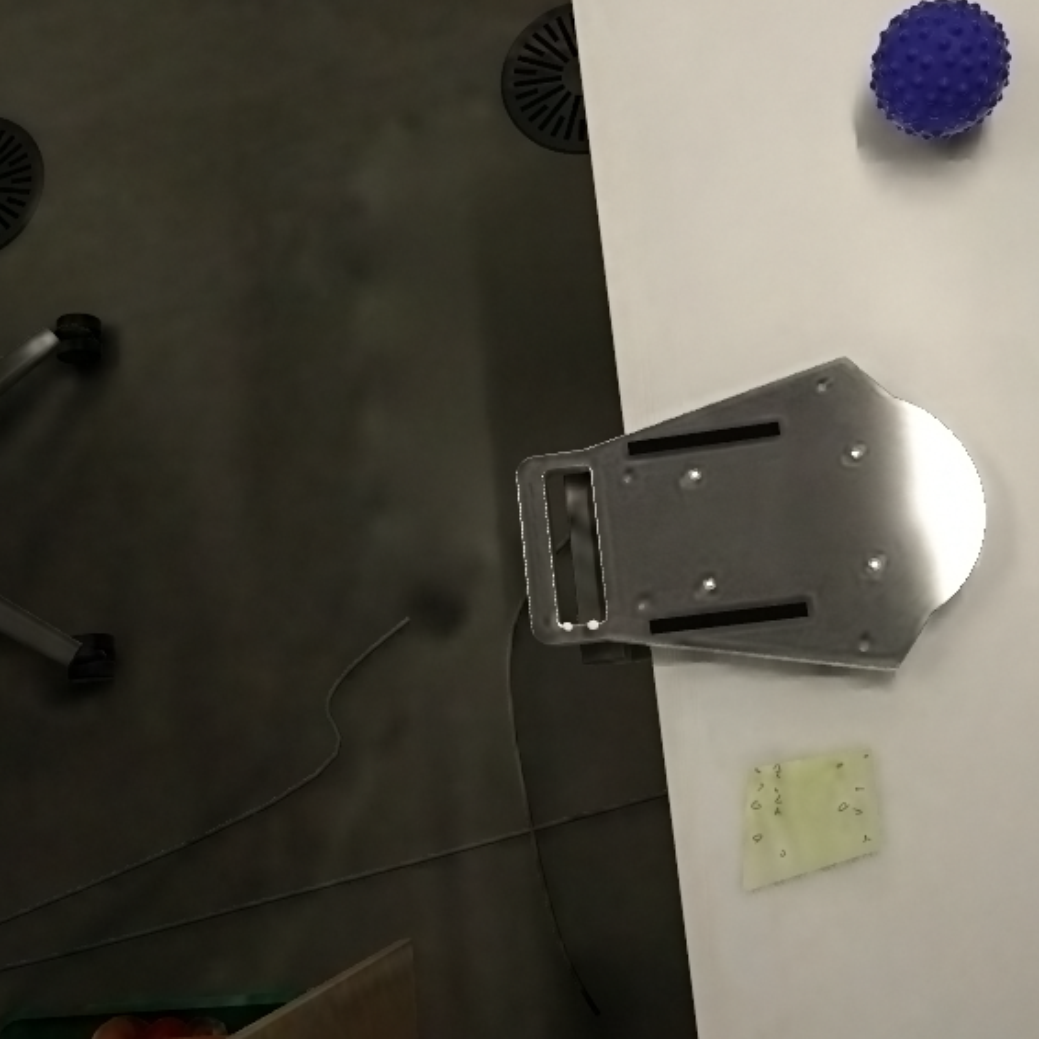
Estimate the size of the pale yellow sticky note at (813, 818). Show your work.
Physical size ≈ 7.8 cm
Edges: (745, 830), (877, 807)
Size in the image = √((877 - 745)² + (830 - 807)²) = 134 px
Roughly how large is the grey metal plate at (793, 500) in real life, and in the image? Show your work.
Physical size ≈ 28.1 cm
Edges: (519, 509), (985, 515)
Size in the image = √((985 - 519)² + (515 - 509)²) = 466 px
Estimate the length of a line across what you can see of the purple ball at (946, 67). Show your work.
Physical size ≈ 8.2 cm
Edges: (870, 67), (1009, 67)
Size in the image = 1009 - 870 = 139 px
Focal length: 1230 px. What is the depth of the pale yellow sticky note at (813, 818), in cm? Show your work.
Distance from the camera = focal length × physical size / size in the image = 1230 × 7.8 / 134 = 71.6 cm
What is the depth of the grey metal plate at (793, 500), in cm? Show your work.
Distance from the camera = focal length × physical size / size in the image = 1230 × 28.1 / 466 = 74.2 cm
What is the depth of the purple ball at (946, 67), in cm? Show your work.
Distance from the camera = focal length × physical size / size in the image = 1230 × 8.2 / 139 = 72.6 cm
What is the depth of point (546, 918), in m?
1.343
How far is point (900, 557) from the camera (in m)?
0.732
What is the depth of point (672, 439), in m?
0.772
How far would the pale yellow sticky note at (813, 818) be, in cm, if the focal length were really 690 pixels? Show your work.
Distance from the camera = focal length × physical size / size in the image = 690 × 7.8 / 134 = 40.2 cm
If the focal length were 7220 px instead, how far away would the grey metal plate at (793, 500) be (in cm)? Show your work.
Distance from the camera = focal length × physical size / size in the image = 7220 × 28.1 / 466 = 435.4 cm
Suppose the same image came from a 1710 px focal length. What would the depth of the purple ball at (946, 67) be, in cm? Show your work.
Distance from the camera = focal length × physical size / size in the image = 1710 × 8.2 / 139 = 100.9 cm
